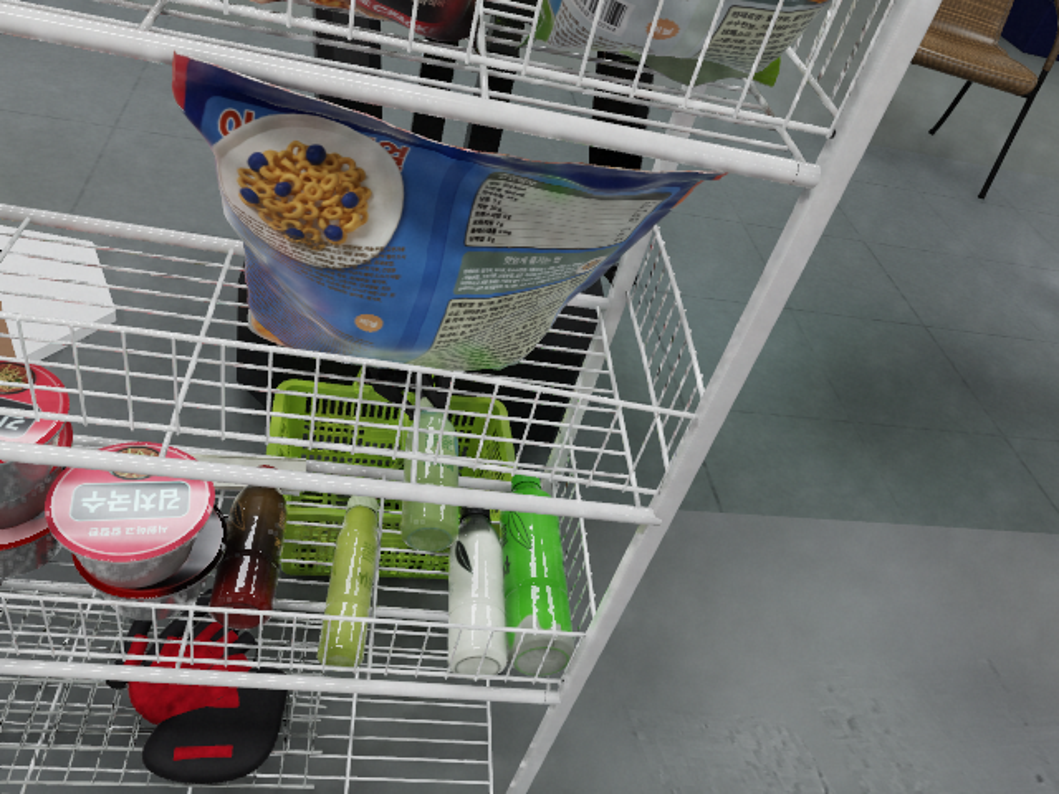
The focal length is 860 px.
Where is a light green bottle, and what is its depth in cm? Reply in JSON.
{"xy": [356, 559], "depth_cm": 80.5}
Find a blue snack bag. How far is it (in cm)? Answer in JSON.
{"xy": [508, 230], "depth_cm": 51.0}
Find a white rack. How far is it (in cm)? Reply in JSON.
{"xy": [846, 156], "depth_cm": 43.1}
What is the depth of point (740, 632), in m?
1.365
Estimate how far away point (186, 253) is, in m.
1.742
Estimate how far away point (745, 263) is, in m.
2.255
